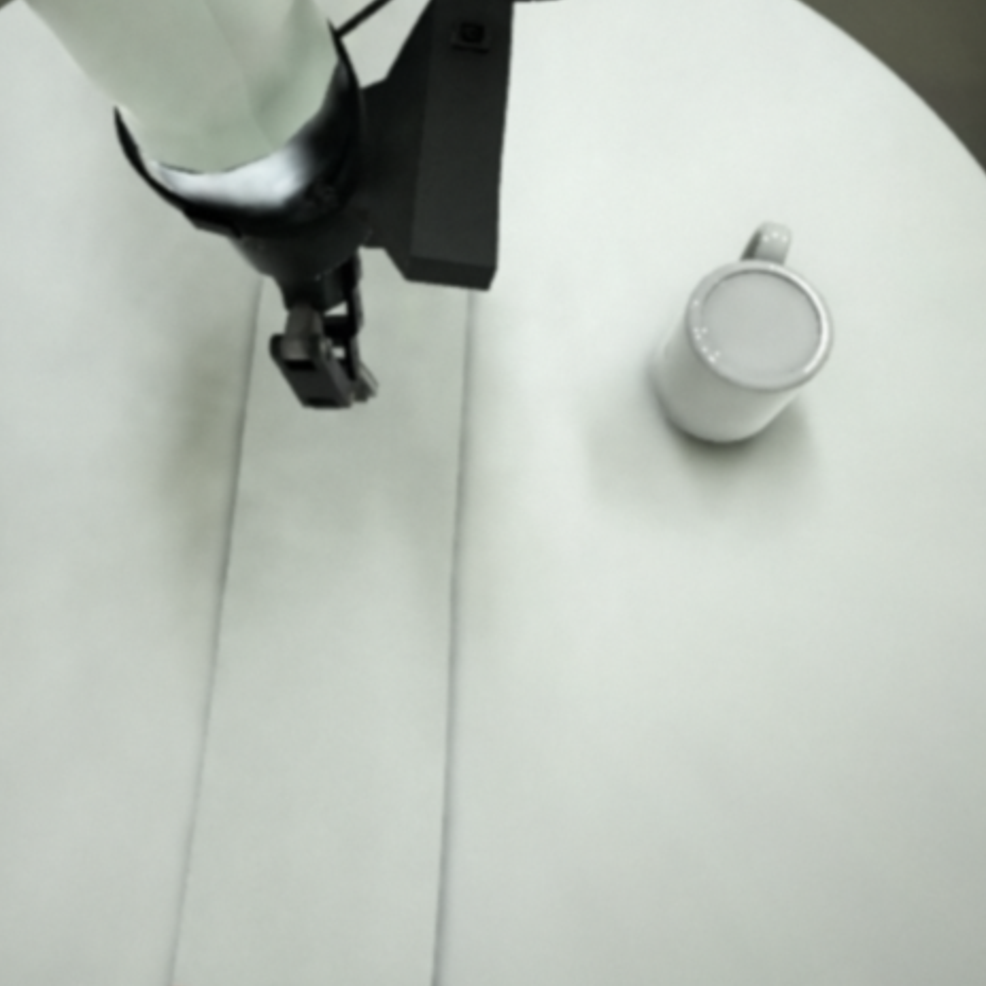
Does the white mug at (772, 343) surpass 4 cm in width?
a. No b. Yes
b.
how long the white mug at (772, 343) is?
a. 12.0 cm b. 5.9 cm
a.
